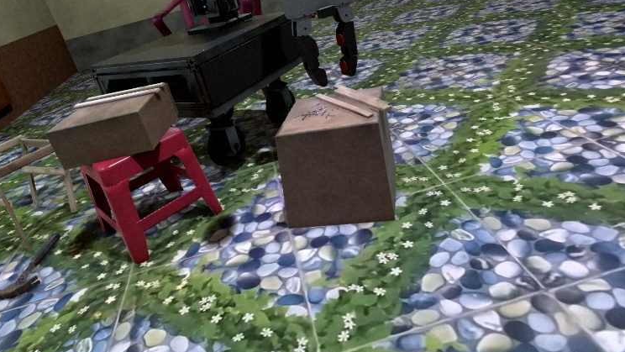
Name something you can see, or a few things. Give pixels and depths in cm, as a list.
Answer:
- brown wooden box [109,128]: 104.6 cm
- red plastic stool [104,186]: 106.8 cm

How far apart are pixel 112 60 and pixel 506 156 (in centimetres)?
127.1

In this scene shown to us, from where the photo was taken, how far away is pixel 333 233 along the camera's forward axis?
1071mm

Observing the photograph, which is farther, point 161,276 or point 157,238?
point 157,238

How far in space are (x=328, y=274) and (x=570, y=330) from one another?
1.438 ft

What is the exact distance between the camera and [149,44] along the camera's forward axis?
1632 mm

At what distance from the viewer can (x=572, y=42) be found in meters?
1.86

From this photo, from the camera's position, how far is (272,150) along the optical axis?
5.161 ft

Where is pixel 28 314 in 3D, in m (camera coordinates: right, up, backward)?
(-0.668, -0.324, -1.060)

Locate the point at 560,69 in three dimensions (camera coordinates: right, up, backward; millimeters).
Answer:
(900, 389, -1634)

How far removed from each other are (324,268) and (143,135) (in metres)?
0.53

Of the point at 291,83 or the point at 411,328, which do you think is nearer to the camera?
the point at 411,328

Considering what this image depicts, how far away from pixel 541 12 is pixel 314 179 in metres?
2.00

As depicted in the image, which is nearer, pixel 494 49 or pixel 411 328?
pixel 411 328

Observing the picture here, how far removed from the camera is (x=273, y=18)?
1501 mm

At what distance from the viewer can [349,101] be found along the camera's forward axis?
110.3 centimetres

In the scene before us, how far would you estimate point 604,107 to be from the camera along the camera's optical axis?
1315 mm

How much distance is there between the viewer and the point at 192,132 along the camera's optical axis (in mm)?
1937
